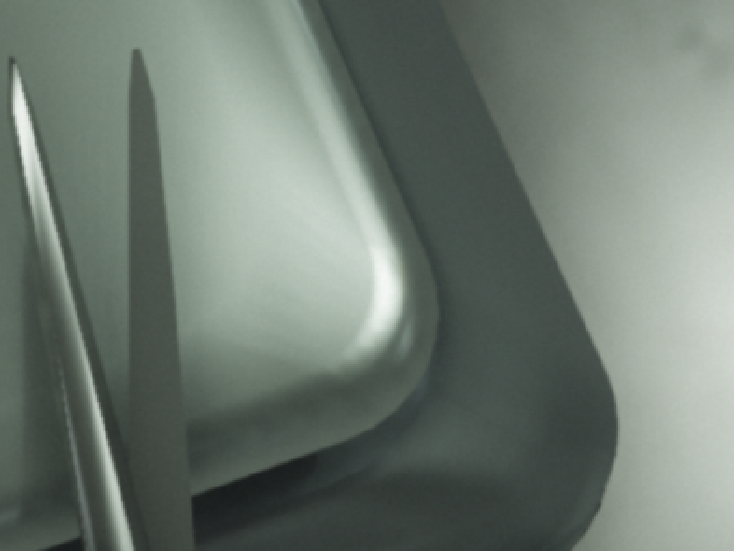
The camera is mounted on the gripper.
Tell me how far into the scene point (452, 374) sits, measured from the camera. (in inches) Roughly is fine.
8 in
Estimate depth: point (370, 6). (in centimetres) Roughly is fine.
23 cm
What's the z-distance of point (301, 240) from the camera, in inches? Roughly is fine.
6 in
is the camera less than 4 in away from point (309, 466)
no
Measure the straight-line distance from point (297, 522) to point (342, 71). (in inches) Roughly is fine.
2 in
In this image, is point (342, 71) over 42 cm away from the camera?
no
